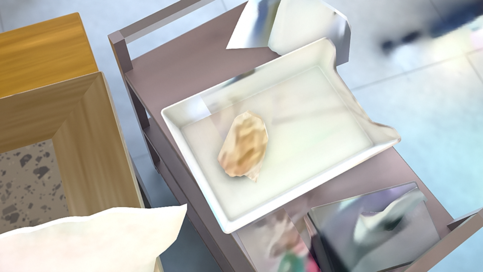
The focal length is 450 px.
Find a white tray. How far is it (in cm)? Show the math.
Position in the image: (299, 95)
Endpoints: (251, 69), (313, 188)
Span in pixels = √((313 - 251)² + (188 - 69)²) = 134 px
Actual span ≈ 25.0 cm
Depth = focal length × actual span / span in pixels = 450 × 25.0 / 134 = 84.0 cm
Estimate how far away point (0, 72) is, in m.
1.117
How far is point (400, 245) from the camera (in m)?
0.726
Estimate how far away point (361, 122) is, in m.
0.876
